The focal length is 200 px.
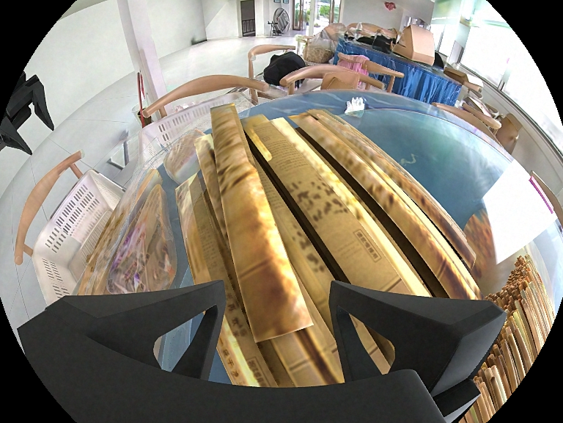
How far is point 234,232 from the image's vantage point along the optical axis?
0.421ft

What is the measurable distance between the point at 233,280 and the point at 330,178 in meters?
0.115

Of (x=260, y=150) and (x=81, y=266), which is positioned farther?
(x=81, y=266)

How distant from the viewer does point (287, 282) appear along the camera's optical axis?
11.0 cm

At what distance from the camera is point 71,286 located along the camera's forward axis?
391 millimetres

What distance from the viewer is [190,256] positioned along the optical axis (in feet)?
0.521

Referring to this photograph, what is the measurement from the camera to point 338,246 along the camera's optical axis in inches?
5.06

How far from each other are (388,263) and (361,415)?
12.8 cm

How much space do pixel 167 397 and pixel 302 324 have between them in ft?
0.312

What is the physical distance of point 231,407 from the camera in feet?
0.046

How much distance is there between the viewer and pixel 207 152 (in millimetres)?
185

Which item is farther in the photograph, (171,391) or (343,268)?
(343,268)

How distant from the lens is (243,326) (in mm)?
121

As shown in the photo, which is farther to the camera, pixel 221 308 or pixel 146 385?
pixel 221 308

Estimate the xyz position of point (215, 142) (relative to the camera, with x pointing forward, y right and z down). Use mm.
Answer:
(185, -65, -68)

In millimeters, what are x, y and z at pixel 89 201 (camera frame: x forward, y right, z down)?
(546, -763, -39)

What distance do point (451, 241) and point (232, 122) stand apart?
255 mm
